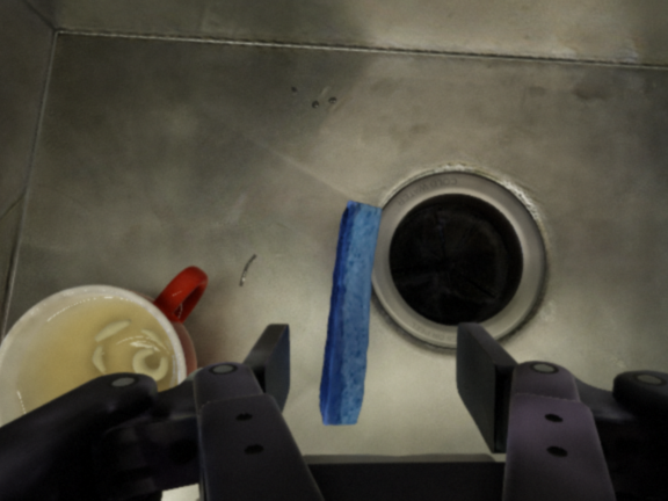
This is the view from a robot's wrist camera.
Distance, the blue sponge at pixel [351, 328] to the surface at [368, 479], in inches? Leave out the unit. 6.0
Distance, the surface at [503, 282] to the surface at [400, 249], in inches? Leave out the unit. 3.0
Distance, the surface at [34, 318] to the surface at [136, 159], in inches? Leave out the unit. 4.8
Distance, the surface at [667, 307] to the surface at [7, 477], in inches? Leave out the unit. 13.0
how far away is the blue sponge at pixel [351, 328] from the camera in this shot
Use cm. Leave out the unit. 21.3
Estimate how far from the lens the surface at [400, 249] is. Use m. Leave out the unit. 0.318
